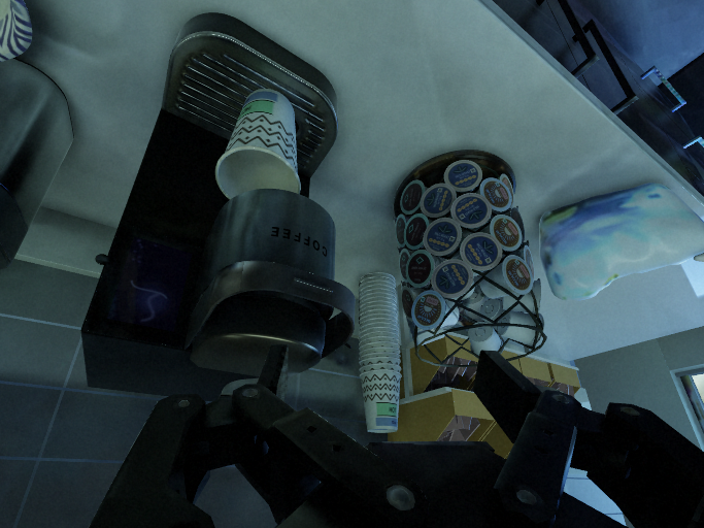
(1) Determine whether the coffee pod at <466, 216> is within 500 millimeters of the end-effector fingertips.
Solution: Yes.
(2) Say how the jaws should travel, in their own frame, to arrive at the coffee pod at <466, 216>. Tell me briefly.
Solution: Shift 162 millimeters right, 46 millimeters up and 312 millimeters forward.
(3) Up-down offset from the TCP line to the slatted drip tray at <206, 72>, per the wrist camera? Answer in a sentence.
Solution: In end-effector coordinates, the vertical delta from the gripper's pointing axis to the slatted drip tray is 198 millimeters up.
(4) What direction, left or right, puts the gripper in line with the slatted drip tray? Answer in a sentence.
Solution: Aligning the TCP with the slatted drip tray requires a shift to the left.
